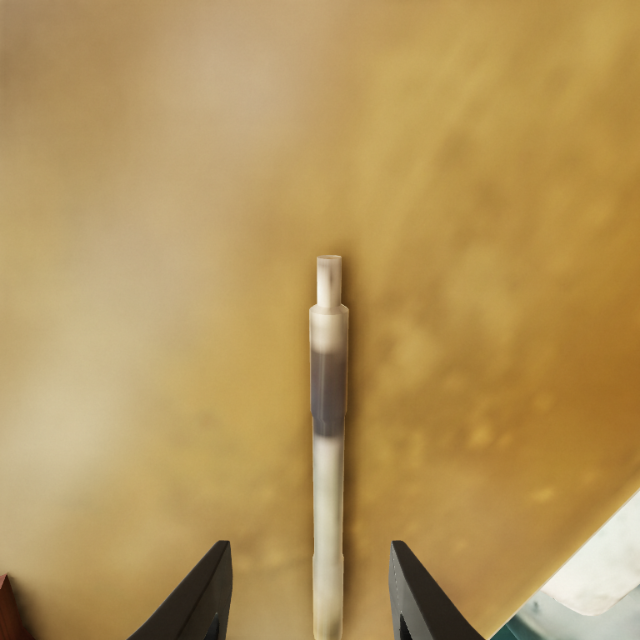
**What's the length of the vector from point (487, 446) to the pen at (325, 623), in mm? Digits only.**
76

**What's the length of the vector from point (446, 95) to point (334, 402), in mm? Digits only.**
79

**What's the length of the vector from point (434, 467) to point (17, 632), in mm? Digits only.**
152

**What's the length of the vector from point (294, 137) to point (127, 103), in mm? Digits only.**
40

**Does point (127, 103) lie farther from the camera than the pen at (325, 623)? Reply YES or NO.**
NO

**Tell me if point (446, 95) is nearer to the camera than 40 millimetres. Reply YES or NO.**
NO

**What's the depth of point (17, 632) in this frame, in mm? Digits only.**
149

